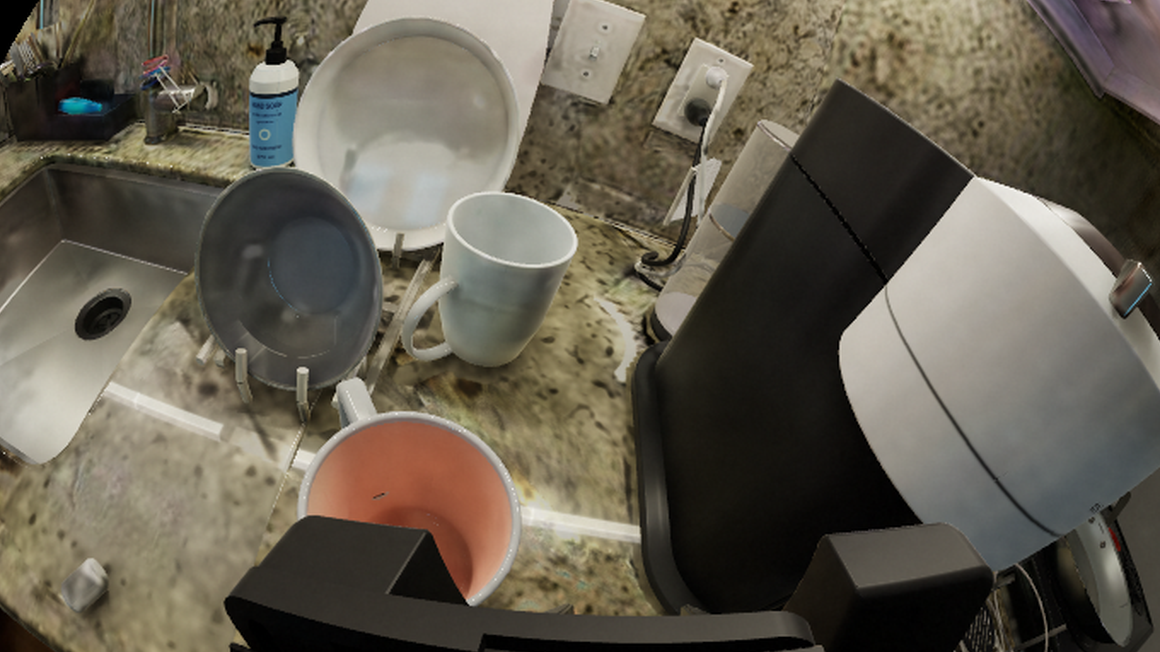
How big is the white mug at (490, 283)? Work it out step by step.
Actual size ≈ 13.3 cm
Edge pixels: (460, 358), (525, 198)
Size in pixels = √((525 - 460)² + (358 - 198)²) = 173 px
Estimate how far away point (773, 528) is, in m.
0.23
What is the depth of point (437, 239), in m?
0.40
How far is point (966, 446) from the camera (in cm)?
12.4
